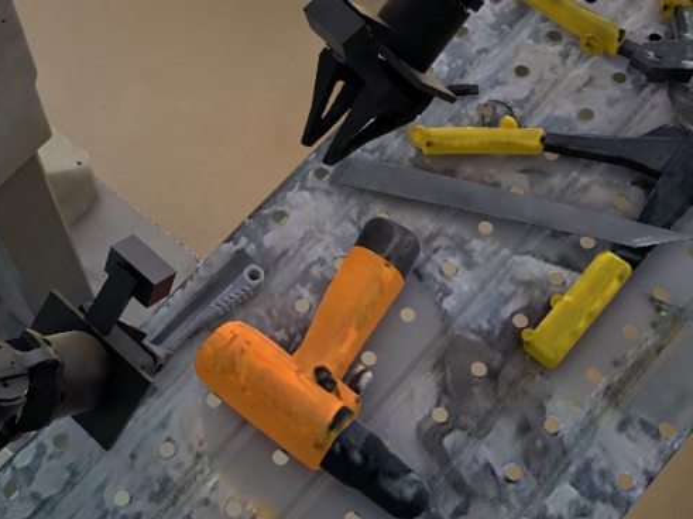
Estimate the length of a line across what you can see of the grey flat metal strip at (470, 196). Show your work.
Physical size ≈ 27.5 cm
Edges: (346, 170), (679, 241)
Size in the image = √((679 − 346)² + (241 − 170)²) = 340 px
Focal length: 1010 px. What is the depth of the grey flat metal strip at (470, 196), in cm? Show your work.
Distance from the camera = focal length × physical size ÷ size in the image = 1010 × 27.5 ÷ 340 = 81.7 cm
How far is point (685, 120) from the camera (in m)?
0.87
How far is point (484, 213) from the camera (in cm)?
83.1
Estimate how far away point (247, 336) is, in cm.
75.8
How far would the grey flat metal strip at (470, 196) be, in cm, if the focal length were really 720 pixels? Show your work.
Distance from the camera = focal length × physical size ÷ size in the image = 720 × 27.5 ÷ 340 = 58.2 cm
